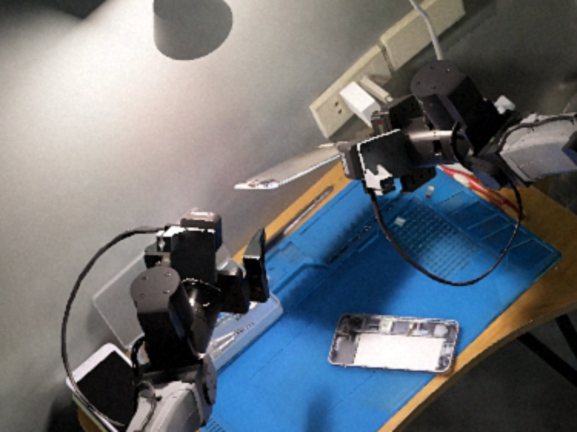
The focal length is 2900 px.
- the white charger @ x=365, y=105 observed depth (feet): 11.6
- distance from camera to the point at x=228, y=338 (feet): 11.5
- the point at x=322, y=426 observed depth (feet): 11.2
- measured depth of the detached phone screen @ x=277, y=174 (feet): 11.0
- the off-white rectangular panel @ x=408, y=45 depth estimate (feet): 11.8
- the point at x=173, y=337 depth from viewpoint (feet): 10.3
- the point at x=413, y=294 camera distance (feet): 11.5
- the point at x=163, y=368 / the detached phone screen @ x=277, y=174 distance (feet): 1.0
